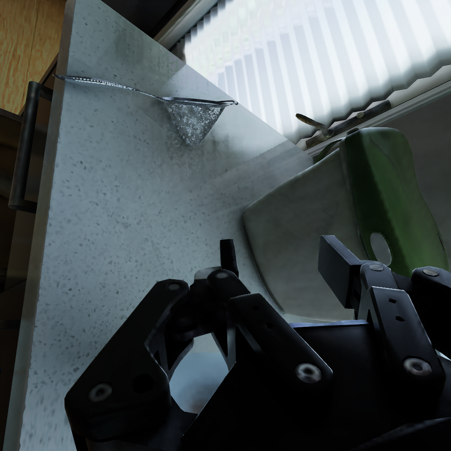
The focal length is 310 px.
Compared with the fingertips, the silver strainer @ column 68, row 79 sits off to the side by 18.3 centimetres left.
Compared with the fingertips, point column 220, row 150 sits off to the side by 1.5 centimetres left.
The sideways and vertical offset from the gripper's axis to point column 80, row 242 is 16.2 centimetres left and 4.7 centimetres down.
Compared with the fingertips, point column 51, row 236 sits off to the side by 18.1 centimetres left.
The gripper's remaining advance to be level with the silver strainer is 21.9 centimetres.
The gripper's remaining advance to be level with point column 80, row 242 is 13.3 centimetres.
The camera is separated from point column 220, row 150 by 53.1 centimetres.
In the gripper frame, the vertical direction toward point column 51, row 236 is down.
